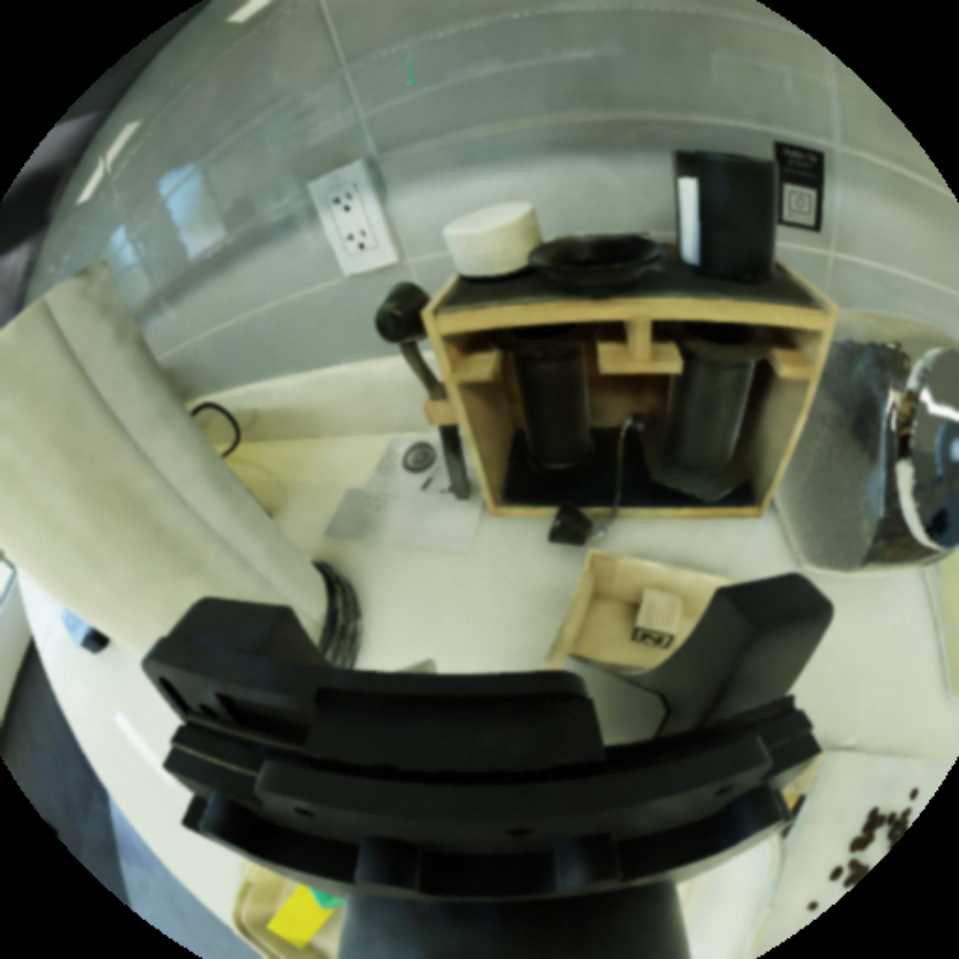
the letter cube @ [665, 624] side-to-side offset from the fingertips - right: 11.1 cm
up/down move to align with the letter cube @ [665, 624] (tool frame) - down: 4.0 cm
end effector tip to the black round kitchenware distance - 23.9 cm
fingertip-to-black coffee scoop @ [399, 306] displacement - left: 6.1 cm, then up: 14.5 cm, then forward: 14.1 cm
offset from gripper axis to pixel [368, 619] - left: 10.6 cm, then down: 10.0 cm
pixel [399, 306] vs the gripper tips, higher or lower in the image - higher
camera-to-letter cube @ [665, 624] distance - 21.3 cm
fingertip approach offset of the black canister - 8.0 cm
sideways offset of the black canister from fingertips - right: 13.9 cm
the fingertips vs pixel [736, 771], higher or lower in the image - higher
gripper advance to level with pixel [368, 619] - 13.1 cm
